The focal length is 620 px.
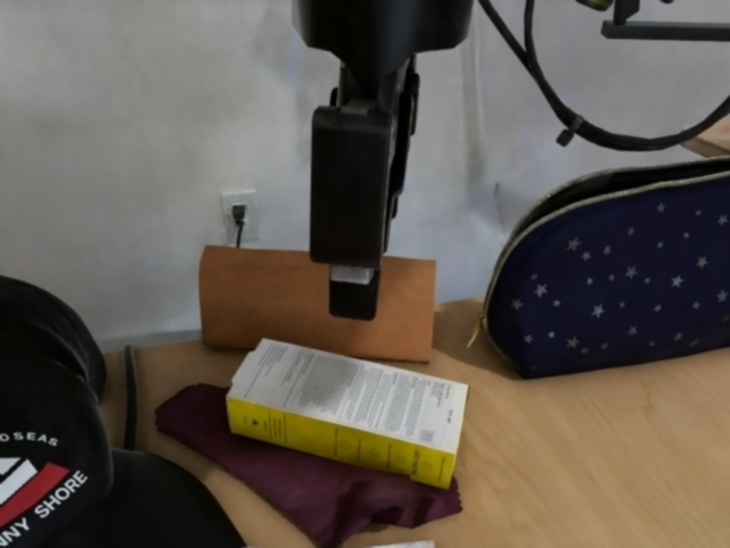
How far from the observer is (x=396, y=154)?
254 mm

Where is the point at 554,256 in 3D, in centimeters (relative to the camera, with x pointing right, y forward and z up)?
(11.5, 37.7, 1.1)

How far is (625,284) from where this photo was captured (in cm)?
39.7

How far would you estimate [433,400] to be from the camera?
351 millimetres

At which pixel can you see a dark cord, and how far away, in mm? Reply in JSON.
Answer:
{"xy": [129, 444], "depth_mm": 342}

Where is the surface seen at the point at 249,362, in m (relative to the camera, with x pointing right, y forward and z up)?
(-0.069, 0.370, -0.052)

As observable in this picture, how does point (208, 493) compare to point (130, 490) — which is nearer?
point (130, 490)

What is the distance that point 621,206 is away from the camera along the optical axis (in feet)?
1.226

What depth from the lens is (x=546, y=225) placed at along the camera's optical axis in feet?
1.219

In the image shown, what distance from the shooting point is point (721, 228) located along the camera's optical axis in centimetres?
40.2

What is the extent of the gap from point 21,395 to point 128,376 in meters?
0.101

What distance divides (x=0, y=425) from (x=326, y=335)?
0.665 ft

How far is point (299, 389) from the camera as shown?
0.354 meters

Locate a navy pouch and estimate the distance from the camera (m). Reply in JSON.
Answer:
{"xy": [658, 241], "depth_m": 0.394}

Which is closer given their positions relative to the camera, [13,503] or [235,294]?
[13,503]

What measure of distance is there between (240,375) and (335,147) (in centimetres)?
19.1

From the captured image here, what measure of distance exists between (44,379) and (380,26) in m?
0.225

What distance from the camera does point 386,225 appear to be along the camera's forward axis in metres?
0.251
